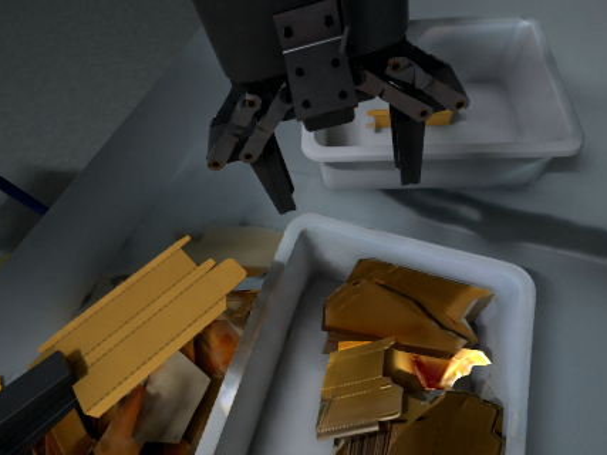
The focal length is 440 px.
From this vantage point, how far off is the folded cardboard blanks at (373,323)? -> 41.0 cm or so.
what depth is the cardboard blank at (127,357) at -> Close to 27.1 cm.
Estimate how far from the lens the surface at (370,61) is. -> The surface at (370,61) sits about 21.9 cm away.
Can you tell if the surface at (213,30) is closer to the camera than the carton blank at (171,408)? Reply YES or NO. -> YES
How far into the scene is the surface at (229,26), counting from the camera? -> I'd estimate 19.0 cm.
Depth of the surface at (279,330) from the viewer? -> Roughly 44.1 cm.
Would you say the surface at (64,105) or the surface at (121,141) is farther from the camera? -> That's the surface at (64,105).
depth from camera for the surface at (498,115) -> Around 61.7 cm.
